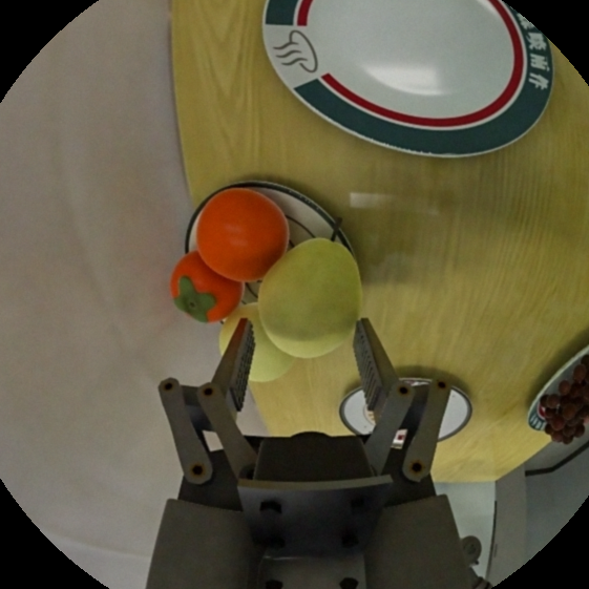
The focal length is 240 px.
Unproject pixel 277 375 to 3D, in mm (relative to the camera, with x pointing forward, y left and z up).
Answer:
(208, 15, -72)

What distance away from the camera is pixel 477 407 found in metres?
0.233

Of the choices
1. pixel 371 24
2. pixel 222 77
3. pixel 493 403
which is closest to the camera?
pixel 371 24

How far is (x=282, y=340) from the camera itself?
0.155m

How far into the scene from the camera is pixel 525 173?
0.337ft

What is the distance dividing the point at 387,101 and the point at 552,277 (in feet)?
0.655

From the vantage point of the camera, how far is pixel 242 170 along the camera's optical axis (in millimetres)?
185

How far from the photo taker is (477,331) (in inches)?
7.23

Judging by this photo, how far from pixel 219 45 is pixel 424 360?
1.178 feet

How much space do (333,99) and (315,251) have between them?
0.103 m

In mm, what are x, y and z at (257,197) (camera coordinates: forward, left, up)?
(157, 25, 66)

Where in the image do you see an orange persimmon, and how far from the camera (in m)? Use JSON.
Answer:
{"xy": [234, 250], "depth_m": 0.154}

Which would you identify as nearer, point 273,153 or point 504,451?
point 273,153

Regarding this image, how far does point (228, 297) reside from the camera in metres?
0.205

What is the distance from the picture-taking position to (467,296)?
0.172m

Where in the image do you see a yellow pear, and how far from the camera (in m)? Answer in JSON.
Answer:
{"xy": [313, 285], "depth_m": 0.141}

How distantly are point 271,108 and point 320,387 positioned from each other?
0.314m

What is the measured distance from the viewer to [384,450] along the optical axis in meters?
0.070

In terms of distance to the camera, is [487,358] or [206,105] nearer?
[206,105]
